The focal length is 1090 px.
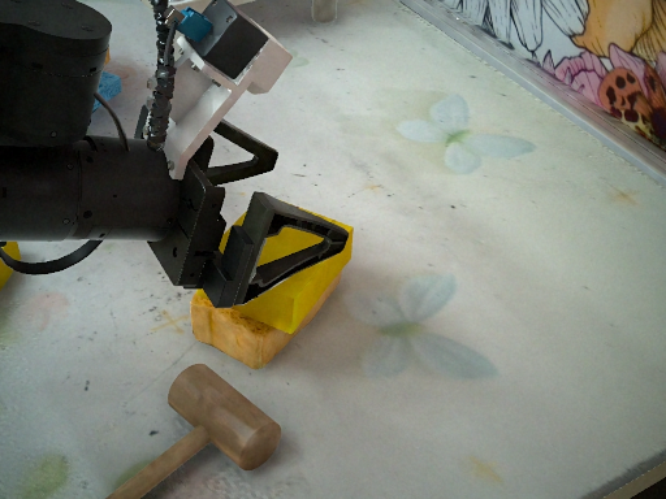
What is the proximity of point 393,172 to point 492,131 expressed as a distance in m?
0.106

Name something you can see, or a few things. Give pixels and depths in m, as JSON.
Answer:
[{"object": "wooden mallet", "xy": [210, 413], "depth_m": 0.629}]

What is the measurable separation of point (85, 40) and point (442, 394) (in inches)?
12.40

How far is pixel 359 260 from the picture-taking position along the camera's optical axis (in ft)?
2.571

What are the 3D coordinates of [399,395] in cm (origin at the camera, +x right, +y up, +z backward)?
(4.2, -9.2, -68.4)

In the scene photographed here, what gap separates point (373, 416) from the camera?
0.670m

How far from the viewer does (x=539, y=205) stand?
841 millimetres

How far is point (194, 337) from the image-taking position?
71.8cm

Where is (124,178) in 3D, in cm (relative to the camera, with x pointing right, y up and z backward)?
(-11.1, 3.8, -57.9)

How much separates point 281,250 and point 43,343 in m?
0.167

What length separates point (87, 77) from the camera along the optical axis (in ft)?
1.743

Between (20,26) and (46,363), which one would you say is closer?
(20,26)

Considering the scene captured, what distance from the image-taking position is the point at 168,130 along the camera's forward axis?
0.599 meters

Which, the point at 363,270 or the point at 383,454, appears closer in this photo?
the point at 383,454

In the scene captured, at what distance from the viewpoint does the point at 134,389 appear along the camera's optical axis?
68.0 centimetres

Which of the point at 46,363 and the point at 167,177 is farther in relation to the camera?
the point at 46,363

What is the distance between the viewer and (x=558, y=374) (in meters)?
0.702

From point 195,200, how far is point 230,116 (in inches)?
13.96
